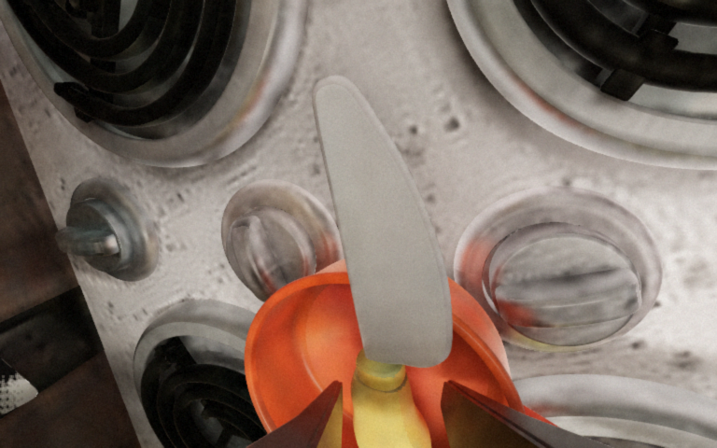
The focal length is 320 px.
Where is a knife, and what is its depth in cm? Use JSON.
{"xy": [395, 334], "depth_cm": 8.5}
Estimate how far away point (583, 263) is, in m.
0.085
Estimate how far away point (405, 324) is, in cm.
8.1
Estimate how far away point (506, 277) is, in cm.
9.3
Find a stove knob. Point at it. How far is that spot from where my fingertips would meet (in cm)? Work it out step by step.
Where the fingertips would meet: at (392, 391), depth ~ 10.2 cm
Stove knob: at (564, 305), depth ~ 8.0 cm
Ahead = object depth - fingertip depth = 8.0 - 10.2 = -2.2 cm
Right of the fingertips ~ 4.1 cm
Down from the fingertips ~ -3.2 cm
Straight-line distance = sqrt(ahead**2 + right**2 + down**2) = sqrt((-2.2)**2 + 4.1**2 + (-3.2)**2) = 5.6 cm
